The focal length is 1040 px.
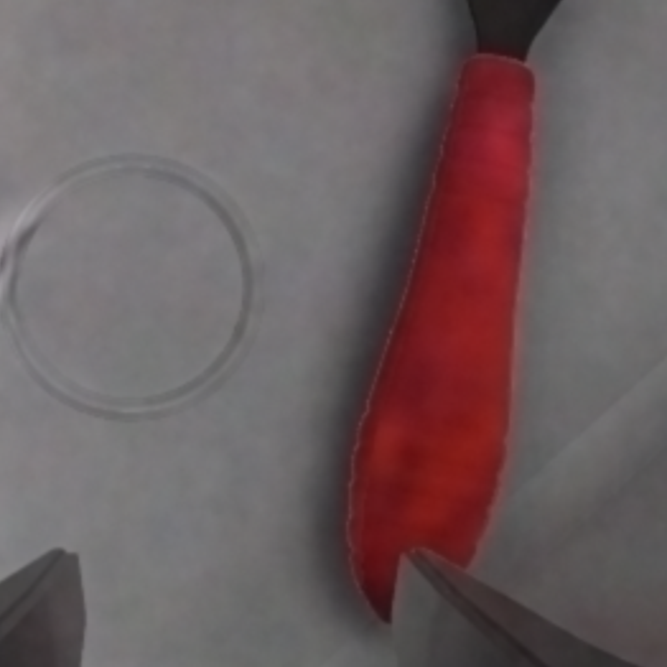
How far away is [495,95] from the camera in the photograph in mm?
152

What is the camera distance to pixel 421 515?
5.82 inches

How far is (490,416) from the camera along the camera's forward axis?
14.8 cm

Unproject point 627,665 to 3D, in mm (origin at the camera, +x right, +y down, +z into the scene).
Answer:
(18, 20, 69)

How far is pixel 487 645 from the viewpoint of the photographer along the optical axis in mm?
76

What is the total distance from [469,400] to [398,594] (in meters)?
0.04

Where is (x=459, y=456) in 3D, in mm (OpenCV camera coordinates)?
(17, 16, 147)

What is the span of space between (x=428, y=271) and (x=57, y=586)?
0.246 ft

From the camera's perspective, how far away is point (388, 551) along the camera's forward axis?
0.15 m

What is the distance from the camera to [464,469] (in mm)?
148

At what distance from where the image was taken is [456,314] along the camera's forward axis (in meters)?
0.15

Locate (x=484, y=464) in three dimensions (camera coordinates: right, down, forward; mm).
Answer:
(20, 18, 149)

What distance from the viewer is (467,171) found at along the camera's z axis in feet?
0.49

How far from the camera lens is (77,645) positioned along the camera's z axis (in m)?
0.10
